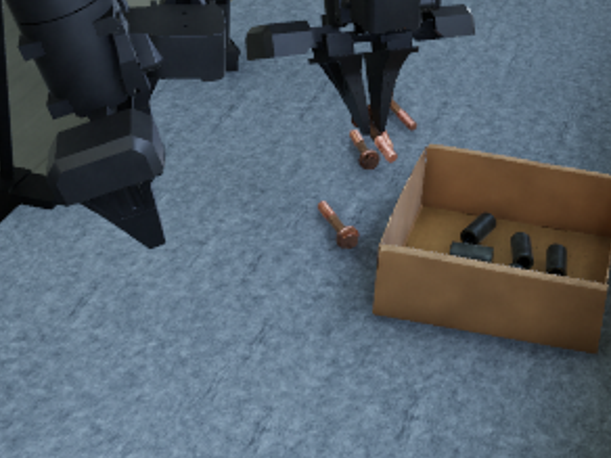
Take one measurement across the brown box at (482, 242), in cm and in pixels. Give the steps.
Real size: about 20.2 cm
Opposite edges: (387, 226), (609, 265)
Size in the image = sqrt((609 - 387)^2 + (265 - 226)^2) = 225 px
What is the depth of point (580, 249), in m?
1.16
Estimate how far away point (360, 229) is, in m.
1.16
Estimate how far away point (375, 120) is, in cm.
111.2
